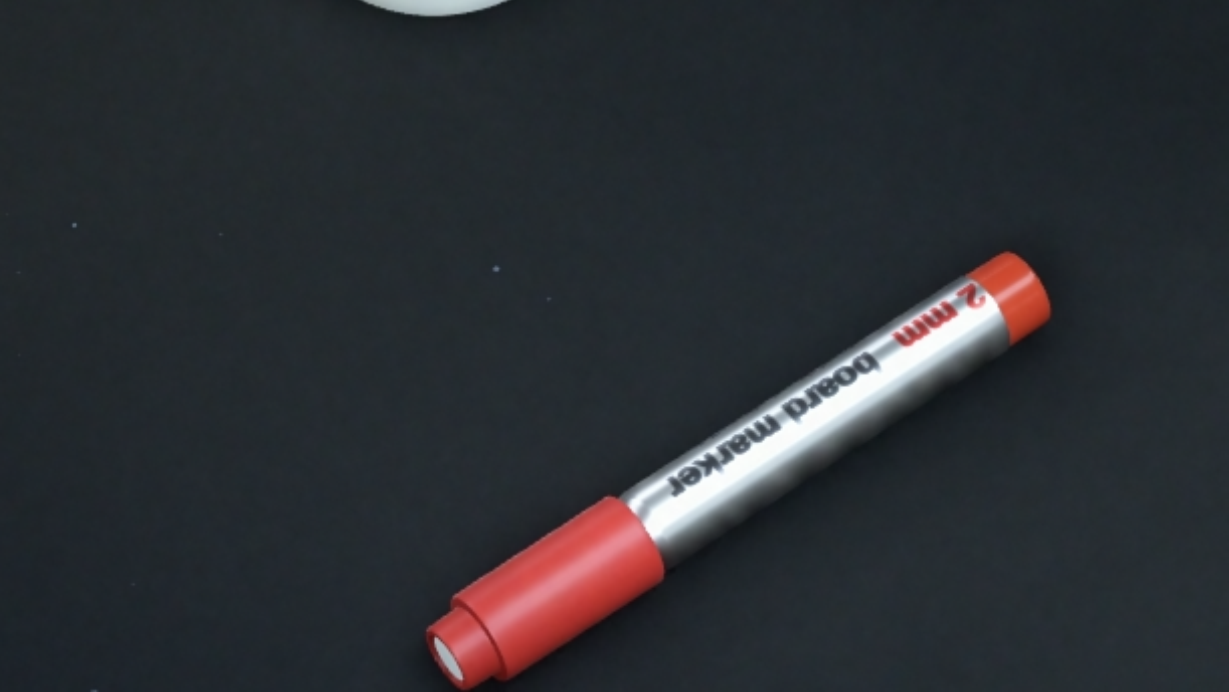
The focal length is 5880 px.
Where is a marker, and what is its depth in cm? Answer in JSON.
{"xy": [773, 455], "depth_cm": 111.9}
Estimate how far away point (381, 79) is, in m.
1.194
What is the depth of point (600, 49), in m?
1.199
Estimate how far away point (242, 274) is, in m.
1.166
